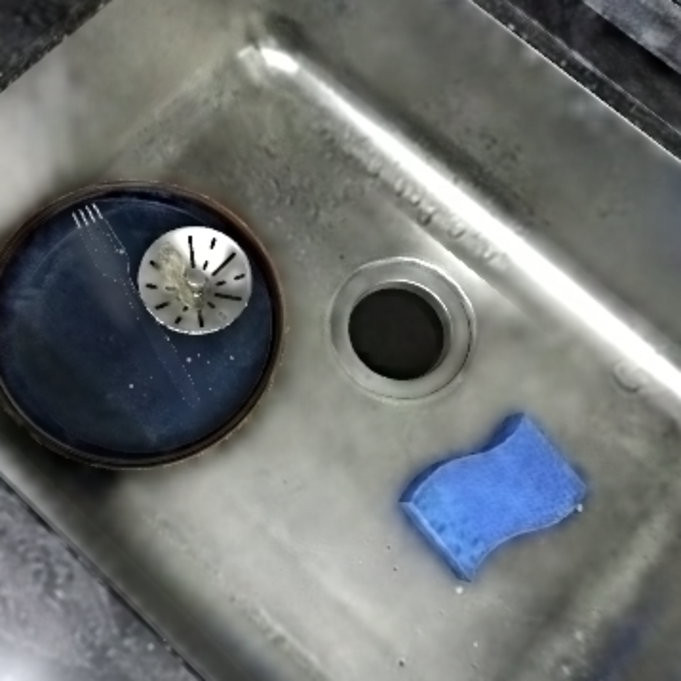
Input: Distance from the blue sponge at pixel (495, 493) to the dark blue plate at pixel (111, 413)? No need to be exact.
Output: In the real scene, the dark blue plate at pixel (111, 413) and the blue sponge at pixel (495, 493) are separated by 11 in, point to point.
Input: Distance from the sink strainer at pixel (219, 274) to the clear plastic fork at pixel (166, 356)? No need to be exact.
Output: In the real scene, the clear plastic fork at pixel (166, 356) and the sink strainer at pixel (219, 274) are separated by 3 in, point to point.
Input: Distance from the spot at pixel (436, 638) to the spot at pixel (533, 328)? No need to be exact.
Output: In the real scene, the spot at pixel (533, 328) and the spot at pixel (436, 638) are separated by 10 in, point to point.
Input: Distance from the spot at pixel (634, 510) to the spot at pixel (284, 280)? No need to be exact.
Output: In the real scene, the spot at pixel (284, 280) and the spot at pixel (634, 510) are separated by 13 in, point to point.
